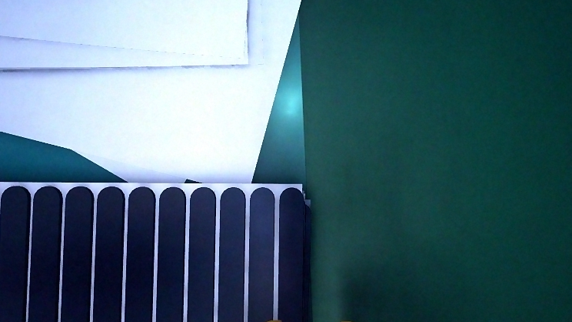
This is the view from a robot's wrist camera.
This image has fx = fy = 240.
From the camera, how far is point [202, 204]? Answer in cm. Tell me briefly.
12.4 centimetres or so.
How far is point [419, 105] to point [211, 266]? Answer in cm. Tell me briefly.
Approximately 14.0 centimetres.
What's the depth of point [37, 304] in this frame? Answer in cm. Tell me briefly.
About 12.9 centimetres from the camera.
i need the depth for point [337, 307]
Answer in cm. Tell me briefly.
Depth: 12.4 centimetres.
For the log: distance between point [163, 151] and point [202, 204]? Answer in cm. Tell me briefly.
roughly 3.7 centimetres
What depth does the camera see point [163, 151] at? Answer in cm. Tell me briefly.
13.5 centimetres.
